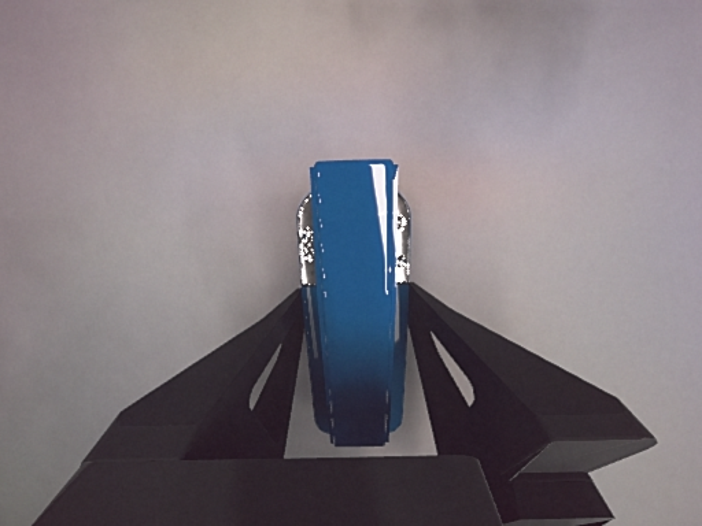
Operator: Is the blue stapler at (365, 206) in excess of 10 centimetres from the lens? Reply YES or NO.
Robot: NO
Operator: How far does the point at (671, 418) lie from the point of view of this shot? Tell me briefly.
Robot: Estimated at 13.3 centimetres.
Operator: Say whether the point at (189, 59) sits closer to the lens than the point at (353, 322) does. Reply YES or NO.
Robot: NO
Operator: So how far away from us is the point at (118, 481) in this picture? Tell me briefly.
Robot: Estimated at 3.4 centimetres.
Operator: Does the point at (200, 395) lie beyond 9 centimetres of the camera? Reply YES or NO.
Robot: NO
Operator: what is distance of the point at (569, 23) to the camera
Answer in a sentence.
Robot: The camera is 11.6 centimetres from the point at (569, 23).
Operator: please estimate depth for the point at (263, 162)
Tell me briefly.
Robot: Estimated at 12.7 centimetres.
